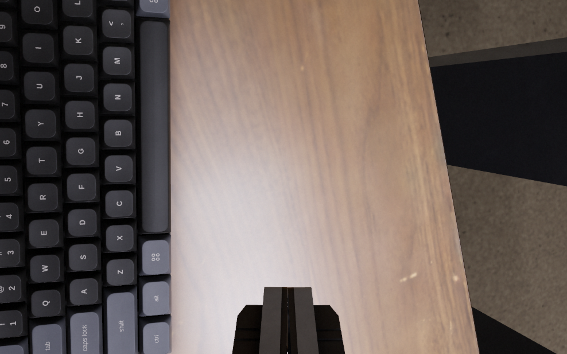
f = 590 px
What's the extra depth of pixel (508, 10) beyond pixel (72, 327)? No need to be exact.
107 centimetres more distance.
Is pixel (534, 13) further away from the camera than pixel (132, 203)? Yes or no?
Yes.
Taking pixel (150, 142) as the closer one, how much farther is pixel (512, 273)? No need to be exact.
Roughly 116 centimetres.
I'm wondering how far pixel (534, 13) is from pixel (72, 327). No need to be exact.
The distance is about 138 centimetres.
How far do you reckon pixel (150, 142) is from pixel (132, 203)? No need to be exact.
I'd say 3 centimetres.
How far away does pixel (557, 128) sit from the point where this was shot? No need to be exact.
That's 61 centimetres.
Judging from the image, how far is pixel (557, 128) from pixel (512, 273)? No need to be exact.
I get 96 centimetres.
